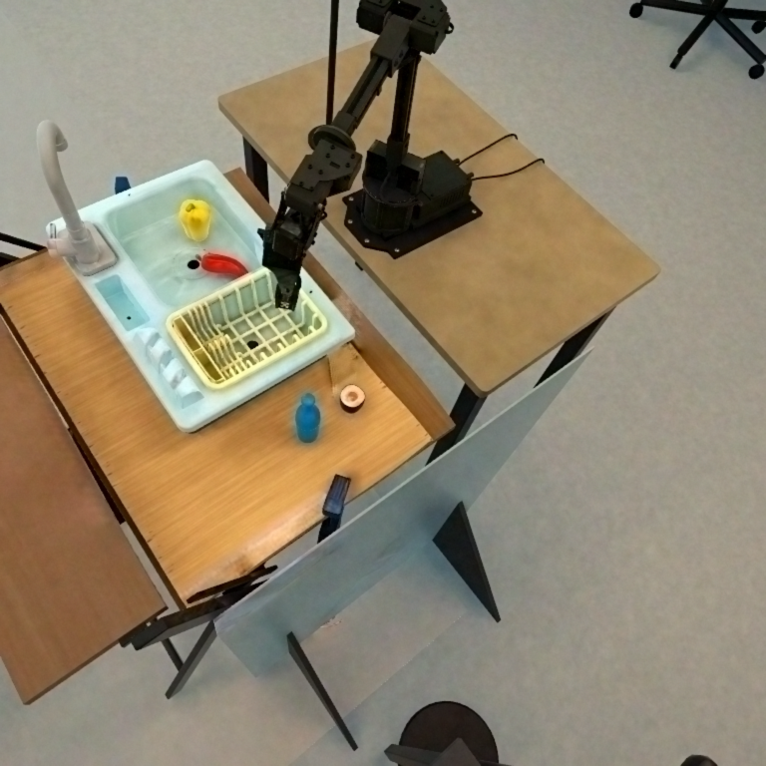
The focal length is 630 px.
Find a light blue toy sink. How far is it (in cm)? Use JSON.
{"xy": [149, 236], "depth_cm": 96.5}
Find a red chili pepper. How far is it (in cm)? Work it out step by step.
Position in the image: (211, 265)
Edge pixels: (198, 260), (247, 269)
Size in the image = sqrt((247 - 198)^2 + (269 - 260)^2) = 50 px
Actual size: about 7.3 cm
Depth = focal length * actual size / size in the image = 630 * 7.3 / 50 = 92.0 cm
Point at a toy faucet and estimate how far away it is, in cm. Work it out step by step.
Position in the image: (94, 250)
Edge pixels: (36, 146), (90, 275)
Size in the image = sqrt((90 - 36)^2 + (275 - 146)^2) = 140 px
Actual size: about 17.8 cm
Depth = focal length * actual size / size in the image = 630 * 17.8 / 140 = 80.1 cm
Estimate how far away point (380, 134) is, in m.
1.207
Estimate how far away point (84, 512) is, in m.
0.703
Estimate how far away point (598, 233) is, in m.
1.147
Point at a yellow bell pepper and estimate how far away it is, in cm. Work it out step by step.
Position in the image: (198, 216)
Edge pixels: (194, 200), (194, 240)
Size in the image = 240 - 200 = 40 px
Actual size: about 6.0 cm
Depth = focal length * actual size / size in the image = 630 * 6.0 / 40 = 94.5 cm
